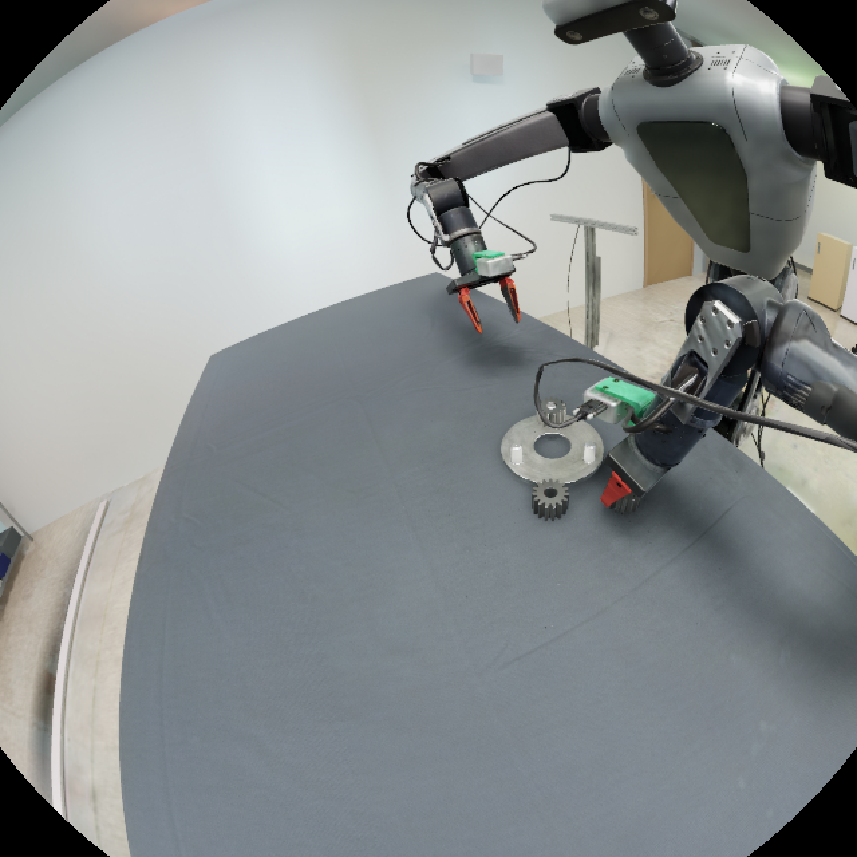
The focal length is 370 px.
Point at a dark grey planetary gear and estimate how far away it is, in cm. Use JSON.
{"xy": [555, 502], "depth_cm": 37.2}
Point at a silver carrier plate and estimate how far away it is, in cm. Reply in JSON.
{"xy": [526, 458], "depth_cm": 45.6}
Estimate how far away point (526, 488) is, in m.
0.429
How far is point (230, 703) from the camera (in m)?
0.265
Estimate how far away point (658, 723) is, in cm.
19.0
